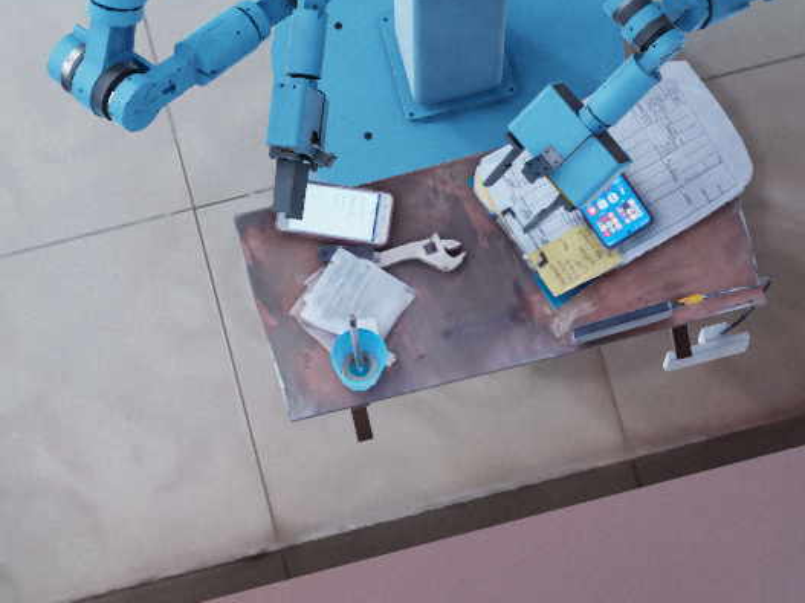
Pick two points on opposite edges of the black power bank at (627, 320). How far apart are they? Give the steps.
Actual size ≈ 13.6 cm
Endpoints: (573, 336), (671, 308)
Size in pixels = √((671 − 573)² + (336 − 308)²) = 102 px
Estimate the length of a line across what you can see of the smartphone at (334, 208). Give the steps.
Actual size ≈ 7.9 cm
Endpoints: (330, 241), (338, 184)
Size in pixels = √((338 − 330)² + (241 − 184)²) = 58 px
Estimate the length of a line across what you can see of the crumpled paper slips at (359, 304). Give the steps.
Actual size ≈ 11.6 cm
Endpoints: (319, 278), (392, 325)
Size in pixels = √((392 − 319)² + (325 − 278)²) = 87 px
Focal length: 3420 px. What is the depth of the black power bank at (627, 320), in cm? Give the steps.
Depth = focal length × actual size / size in pixels = 3420 × 13.6 / 102 = 456.0 cm
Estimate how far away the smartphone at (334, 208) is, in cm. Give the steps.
Depth = focal length × actual size / size in pixels = 3420 × 7.9 / 58 = 465.8 cm
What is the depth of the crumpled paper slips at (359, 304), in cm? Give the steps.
Depth = focal length × actual size / size in pixels = 3420 × 11.6 / 87 = 456.0 cm
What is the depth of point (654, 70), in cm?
430.6
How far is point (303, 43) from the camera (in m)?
4.523
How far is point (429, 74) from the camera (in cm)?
518.4
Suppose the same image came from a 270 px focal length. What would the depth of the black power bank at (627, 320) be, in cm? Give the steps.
Depth = focal length × actual size / size in pixels = 270 × 13.6 / 102 = 36.0 cm
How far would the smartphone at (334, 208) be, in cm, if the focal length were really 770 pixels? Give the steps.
Depth = focal length × actual size / size in pixels = 770 × 7.9 / 58 = 104.9 cm
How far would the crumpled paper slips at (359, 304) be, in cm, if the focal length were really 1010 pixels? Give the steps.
Depth = focal length × actual size / size in pixels = 1010 × 11.6 / 87 = 134.7 cm
